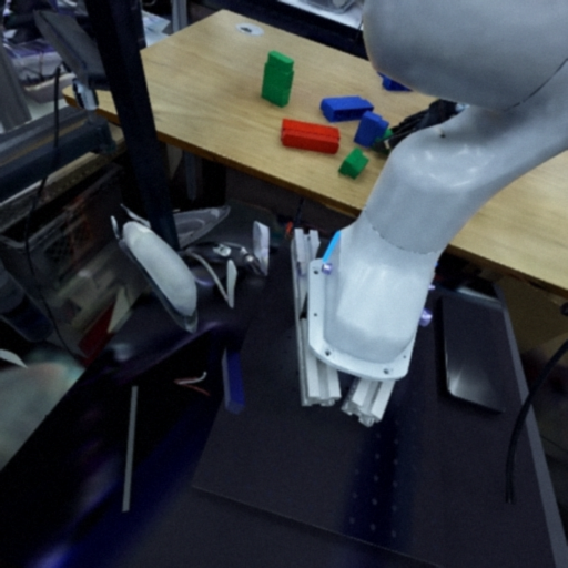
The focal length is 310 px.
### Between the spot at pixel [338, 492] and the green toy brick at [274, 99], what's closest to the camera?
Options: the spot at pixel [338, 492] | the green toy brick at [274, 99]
the spot at pixel [338, 492]

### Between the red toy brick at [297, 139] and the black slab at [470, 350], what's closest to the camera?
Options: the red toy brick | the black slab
the black slab

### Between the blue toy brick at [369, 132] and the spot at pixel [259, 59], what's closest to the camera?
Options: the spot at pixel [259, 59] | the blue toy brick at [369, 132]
the blue toy brick at [369, 132]

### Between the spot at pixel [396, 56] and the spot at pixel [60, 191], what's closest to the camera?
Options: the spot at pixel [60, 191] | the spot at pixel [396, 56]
the spot at pixel [396, 56]

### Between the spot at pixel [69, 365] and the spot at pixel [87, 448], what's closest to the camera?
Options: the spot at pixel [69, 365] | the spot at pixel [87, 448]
the spot at pixel [87, 448]

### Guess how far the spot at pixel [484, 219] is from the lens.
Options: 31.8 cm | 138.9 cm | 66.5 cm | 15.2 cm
66.5 cm

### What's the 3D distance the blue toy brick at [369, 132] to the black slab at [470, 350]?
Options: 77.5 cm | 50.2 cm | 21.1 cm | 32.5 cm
50.2 cm

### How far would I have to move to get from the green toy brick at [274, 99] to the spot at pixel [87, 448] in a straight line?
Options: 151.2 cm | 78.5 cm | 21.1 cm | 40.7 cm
78.5 cm

